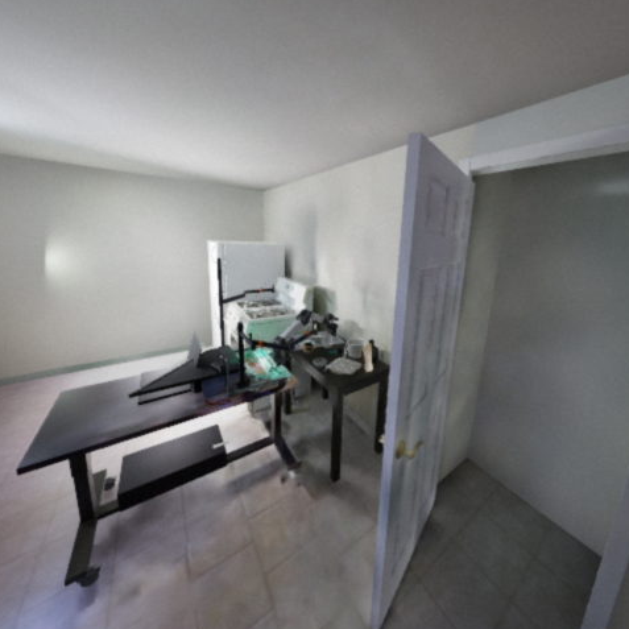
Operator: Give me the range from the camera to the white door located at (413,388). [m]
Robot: around 1.02 m
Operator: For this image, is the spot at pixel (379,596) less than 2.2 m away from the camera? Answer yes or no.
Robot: yes
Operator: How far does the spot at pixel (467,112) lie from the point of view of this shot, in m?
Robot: around 1.04 m
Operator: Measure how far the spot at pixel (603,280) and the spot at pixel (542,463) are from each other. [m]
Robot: around 1.21 m
